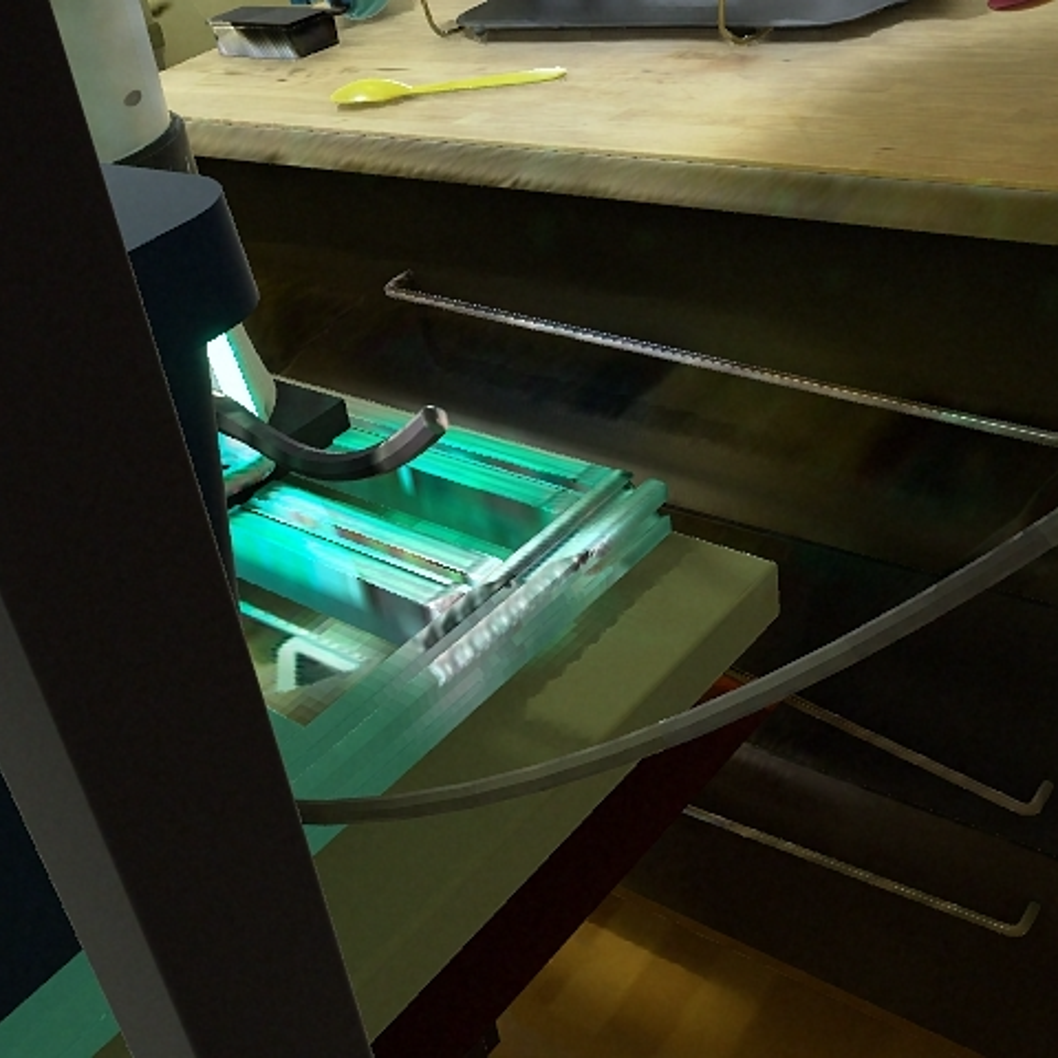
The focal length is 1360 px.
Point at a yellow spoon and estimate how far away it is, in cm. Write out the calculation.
Location: (349, 91)
Edge pixels: (332, 92), (559, 77)
Span in pixels = sqrt((559 - 332)^2 + (92 - 77)^2) = 227 px
Actual span: about 15.5 cm
Distance = focal length * actual span / span in pixels = 1360 * 15.5 / 227 = 92.9 cm
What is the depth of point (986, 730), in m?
0.86
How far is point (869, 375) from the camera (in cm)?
77.9
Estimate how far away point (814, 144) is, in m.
0.72
